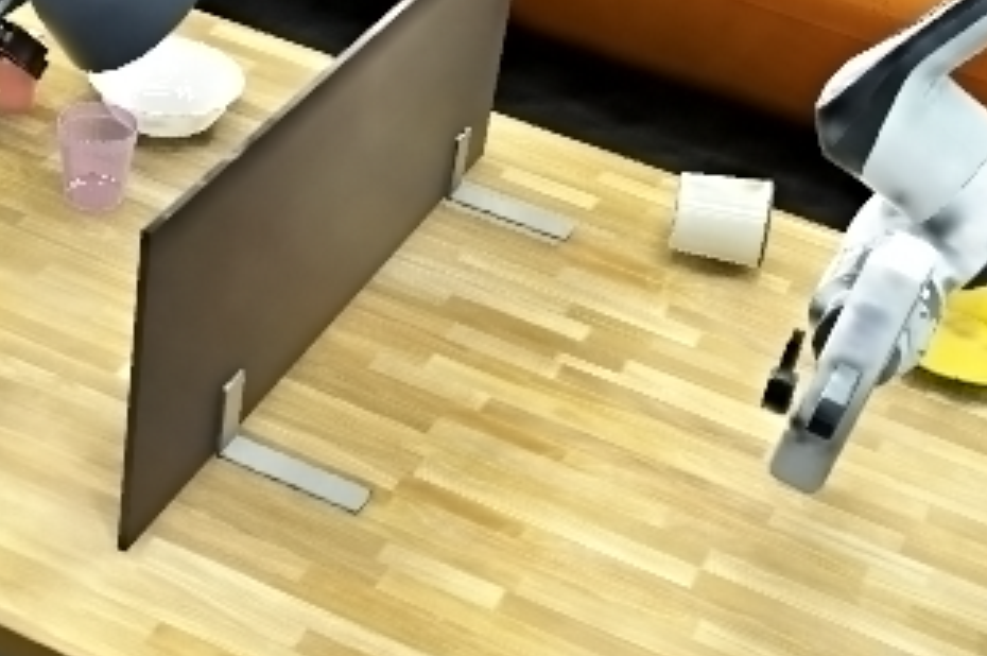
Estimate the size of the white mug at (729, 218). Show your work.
Real size ~ 9.1 cm
Endpoints: (675, 209), (770, 225)
Size in the image = sqrt((770 - 675)**2 + (225 - 209)**2) = 96 px
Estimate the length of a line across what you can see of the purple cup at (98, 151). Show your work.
Real size ~ 10.4 cm
Endpoints: (98, 102), (98, 210)
Size in the image = 210 - 102 = 108 px
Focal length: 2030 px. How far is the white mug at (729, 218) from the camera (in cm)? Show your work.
Distance from the camera = focal length * real size / size in the image = 2030 * 9.1 / 96 = 192.4 cm
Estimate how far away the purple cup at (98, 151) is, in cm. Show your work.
Distance from the camera = focal length * real size / size in the image = 2030 * 10.4 / 108 = 195.5 cm
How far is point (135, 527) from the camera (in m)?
1.530
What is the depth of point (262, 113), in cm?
210.9
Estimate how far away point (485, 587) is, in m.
1.549
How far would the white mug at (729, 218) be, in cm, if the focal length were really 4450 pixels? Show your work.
Distance from the camera = focal length * real size / size in the image = 4450 * 9.1 / 96 = 421.8 cm
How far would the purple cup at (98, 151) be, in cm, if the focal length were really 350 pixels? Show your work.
Distance from the camera = focal length * real size / size in the image = 350 * 10.4 / 108 = 33.7 cm
